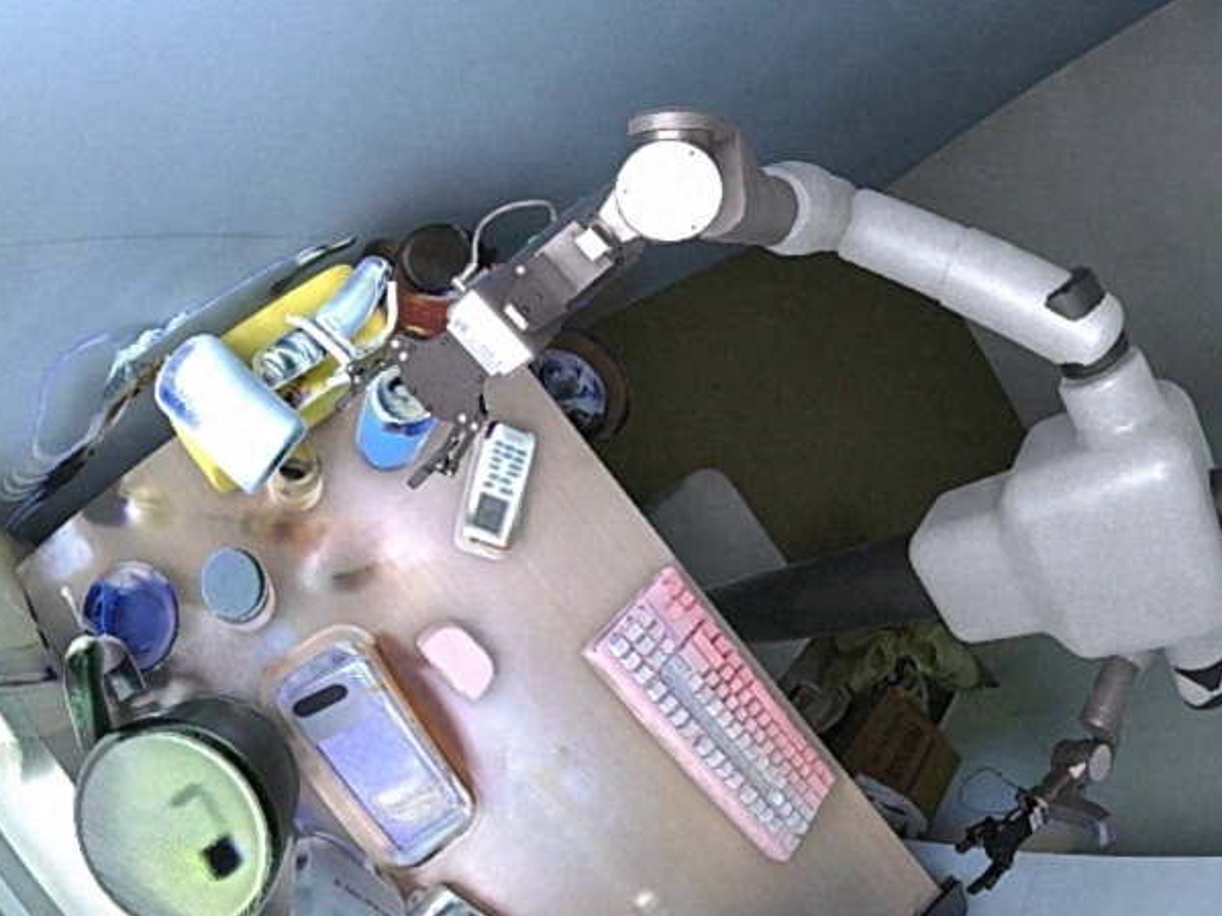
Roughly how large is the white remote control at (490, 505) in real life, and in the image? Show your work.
Actual size ≈ 13.4 cm
Edge pixels: (480, 554), (509, 424)
Size in the image = sqrt((509 - 480)^2 + (554 - 424)^2) = 133 px
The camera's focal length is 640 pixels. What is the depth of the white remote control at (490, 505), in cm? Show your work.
Depth = focal length * actual size / size in the image = 640 * 13.4 / 133 = 64.5 cm
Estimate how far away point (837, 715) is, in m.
1.698
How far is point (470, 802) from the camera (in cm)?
50.5
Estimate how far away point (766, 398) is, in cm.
194.3
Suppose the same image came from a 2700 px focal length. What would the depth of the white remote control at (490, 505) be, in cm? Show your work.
Depth = focal length * actual size / size in the image = 2700 * 13.4 / 133 = 272.0 cm
